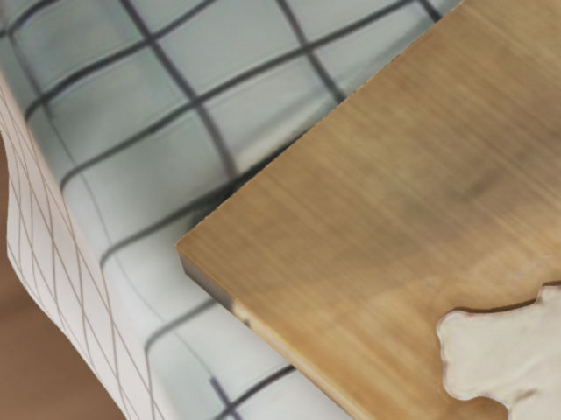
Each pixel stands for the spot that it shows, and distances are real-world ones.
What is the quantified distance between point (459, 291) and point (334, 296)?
0.137ft

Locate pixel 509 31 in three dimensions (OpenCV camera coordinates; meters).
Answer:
(0.082, -0.064, 0.768)

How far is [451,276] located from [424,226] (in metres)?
0.022

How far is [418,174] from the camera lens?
739mm

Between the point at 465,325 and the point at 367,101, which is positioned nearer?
the point at 465,325

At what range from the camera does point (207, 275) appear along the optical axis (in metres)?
0.726

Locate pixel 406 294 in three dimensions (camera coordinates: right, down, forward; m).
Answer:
(0.042, 0.028, 0.714)

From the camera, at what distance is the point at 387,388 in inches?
27.38

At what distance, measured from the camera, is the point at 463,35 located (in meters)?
0.770

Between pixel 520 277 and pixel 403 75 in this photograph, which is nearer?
pixel 520 277

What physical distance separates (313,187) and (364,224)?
0.077ft

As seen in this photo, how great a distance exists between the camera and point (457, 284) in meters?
0.714

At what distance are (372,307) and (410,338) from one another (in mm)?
17

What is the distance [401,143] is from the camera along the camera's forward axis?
747mm

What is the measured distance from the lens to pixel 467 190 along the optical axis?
2.407 ft

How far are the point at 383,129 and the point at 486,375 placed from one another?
106mm

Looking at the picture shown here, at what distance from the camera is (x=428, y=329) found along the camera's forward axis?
0.706 metres

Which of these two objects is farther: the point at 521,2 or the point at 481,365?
the point at 521,2

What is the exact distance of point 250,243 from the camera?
2.395ft

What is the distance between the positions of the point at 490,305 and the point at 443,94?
0.289 feet

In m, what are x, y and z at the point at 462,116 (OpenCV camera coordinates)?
(0.064, -0.033, 0.750)
